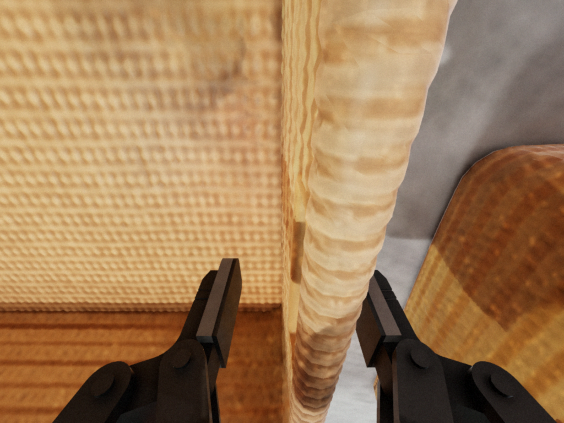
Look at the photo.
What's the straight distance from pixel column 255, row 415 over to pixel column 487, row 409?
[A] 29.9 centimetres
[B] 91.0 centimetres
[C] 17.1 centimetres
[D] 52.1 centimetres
C
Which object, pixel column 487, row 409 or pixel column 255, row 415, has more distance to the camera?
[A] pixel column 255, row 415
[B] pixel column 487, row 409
A
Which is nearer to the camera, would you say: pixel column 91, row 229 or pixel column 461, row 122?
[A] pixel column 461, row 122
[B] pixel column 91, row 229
A
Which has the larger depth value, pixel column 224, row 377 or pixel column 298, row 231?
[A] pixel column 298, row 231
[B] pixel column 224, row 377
B
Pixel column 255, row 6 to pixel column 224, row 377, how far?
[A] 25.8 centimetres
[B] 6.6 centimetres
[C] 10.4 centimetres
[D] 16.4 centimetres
A
